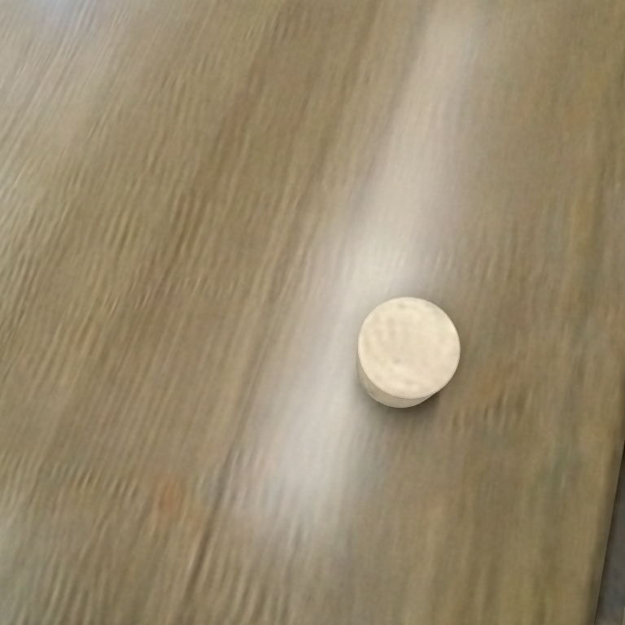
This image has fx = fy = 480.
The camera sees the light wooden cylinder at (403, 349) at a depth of 13.6 cm.
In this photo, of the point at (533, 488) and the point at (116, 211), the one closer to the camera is the point at (533, 488).
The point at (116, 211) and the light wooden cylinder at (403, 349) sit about 12.7 cm from each other.
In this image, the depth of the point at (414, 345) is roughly 13.6 cm.
